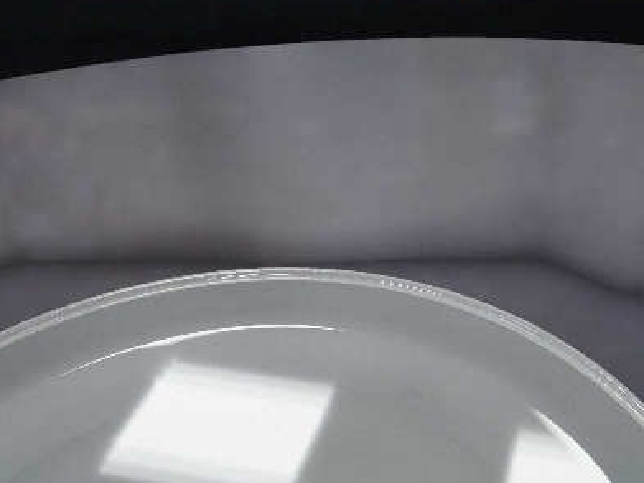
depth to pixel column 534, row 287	29.6cm
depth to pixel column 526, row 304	29.1cm
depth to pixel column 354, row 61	27.9cm
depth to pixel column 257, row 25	1.9cm
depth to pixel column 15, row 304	31.2cm
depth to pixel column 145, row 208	31.7cm
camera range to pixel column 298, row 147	29.7cm
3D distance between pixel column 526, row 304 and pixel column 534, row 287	0.9cm
